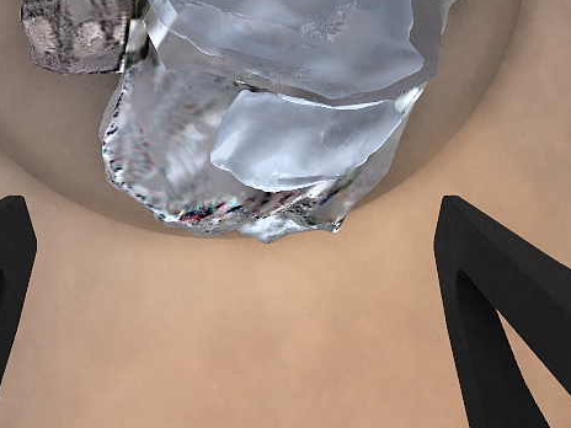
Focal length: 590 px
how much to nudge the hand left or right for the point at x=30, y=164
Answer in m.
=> left: 0.084
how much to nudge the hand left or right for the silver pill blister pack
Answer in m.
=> left: 0.047
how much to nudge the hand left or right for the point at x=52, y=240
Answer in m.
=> left: 0.074
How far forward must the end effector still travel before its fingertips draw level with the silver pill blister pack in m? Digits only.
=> 0.060
